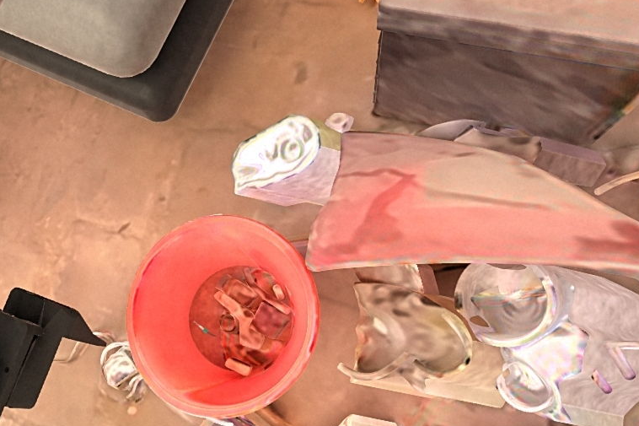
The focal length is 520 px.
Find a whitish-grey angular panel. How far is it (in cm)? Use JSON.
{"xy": [567, 354], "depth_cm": 44.1}
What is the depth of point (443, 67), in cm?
47.7
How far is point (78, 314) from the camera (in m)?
0.357
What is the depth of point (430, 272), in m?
0.517
